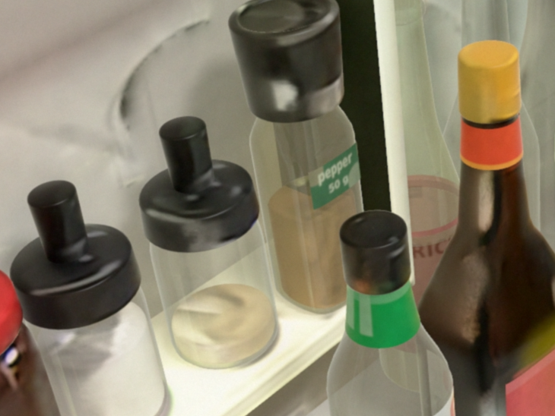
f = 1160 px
Please give distance of the pepper grinder near (308, 203) from the black top spice jar near (211, 274). (in cm) Answer in JSON.
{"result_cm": 6.6}
The black top spice jar near (211, 274) is how far from the camera (cm)? Answer in JSON.
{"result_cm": 60.3}
Checking: how far is the pepper grinder near (308, 203) from my camera right now (cm)? Answer in JSON.
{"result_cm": 62.1}
how far is the spot at pixel (51, 192) from the spot at pixel (511, 385) in real life
(in cm) Answer in JSON.
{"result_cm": 30.0}
